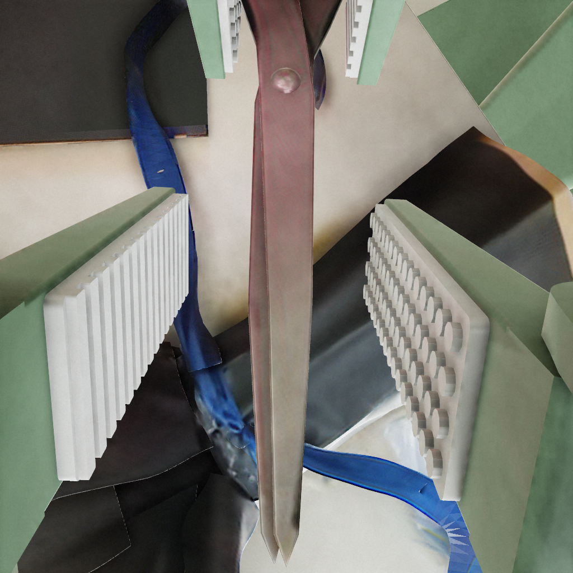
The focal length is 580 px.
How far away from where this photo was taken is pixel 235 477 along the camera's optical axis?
221 mm

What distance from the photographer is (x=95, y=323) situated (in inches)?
2.51

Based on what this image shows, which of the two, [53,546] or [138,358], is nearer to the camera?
[138,358]

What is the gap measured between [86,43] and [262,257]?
22.5 cm

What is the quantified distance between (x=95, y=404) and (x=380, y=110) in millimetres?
258

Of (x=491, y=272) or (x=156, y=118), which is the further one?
(x=156, y=118)

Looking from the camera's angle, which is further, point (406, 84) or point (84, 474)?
point (406, 84)

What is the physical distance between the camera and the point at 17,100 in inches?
11.34

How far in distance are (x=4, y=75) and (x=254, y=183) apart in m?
0.225

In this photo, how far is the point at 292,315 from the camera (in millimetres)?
116

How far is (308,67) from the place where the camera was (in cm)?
13.5

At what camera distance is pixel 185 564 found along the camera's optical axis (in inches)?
7.00

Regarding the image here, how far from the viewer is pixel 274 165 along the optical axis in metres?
0.127

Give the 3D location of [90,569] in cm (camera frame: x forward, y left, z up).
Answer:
(18.0, 6.1, -8.8)

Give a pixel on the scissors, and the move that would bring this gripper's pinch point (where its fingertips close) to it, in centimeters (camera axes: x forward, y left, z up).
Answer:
(286,351), offset (-0.9, -0.2, -2.1)

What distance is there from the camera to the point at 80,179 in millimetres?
288

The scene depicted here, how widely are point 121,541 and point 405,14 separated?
27.3cm

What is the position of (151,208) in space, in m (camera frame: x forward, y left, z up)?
(0.100, 0.024, 0.013)
